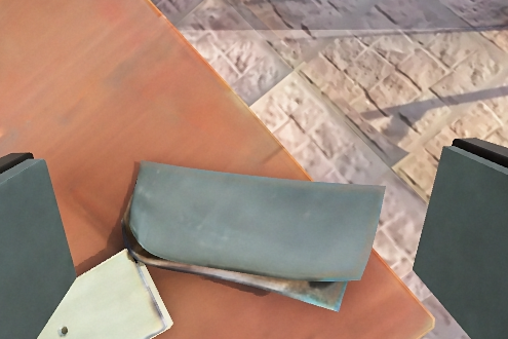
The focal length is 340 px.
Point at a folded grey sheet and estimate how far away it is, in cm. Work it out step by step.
Location: (171, 229)
Endpoints: (131, 193), (371, 251)
Apparent span = √((371 - 131)² + (251 - 193)²) = 247 px
Real span ≈ 12.6 cm
Depth = focal length · real span / apparent span = 340 · 12.6 / 247 = 17.3 cm
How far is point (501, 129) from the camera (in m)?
0.840
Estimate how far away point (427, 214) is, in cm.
6.9
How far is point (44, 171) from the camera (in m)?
0.065
